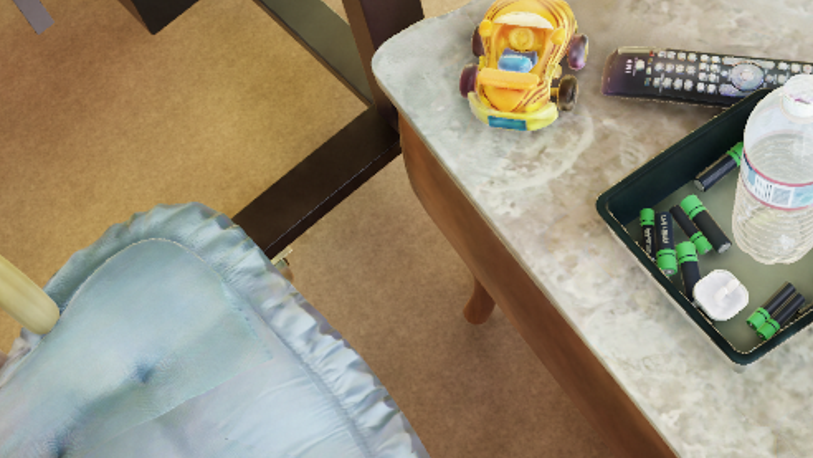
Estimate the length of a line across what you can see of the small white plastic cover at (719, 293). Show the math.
Actual size ≈ 3.5 cm
Edges: (705, 277), (736, 314)
Size in pixels = √((736 − 705)² + (314 − 277)²) = 48 px
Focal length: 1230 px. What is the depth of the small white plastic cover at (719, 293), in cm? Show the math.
Distance from the camera = focal length × actual size / size in pixels = 1230 × 3.5 / 48 = 89.7 cm
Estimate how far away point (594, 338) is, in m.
0.938
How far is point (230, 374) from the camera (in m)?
1.104
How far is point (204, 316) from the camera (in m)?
1.136
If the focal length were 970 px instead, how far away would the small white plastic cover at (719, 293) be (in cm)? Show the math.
Distance from the camera = focal length × actual size / size in pixels = 970 × 3.5 / 48 = 70.7 cm
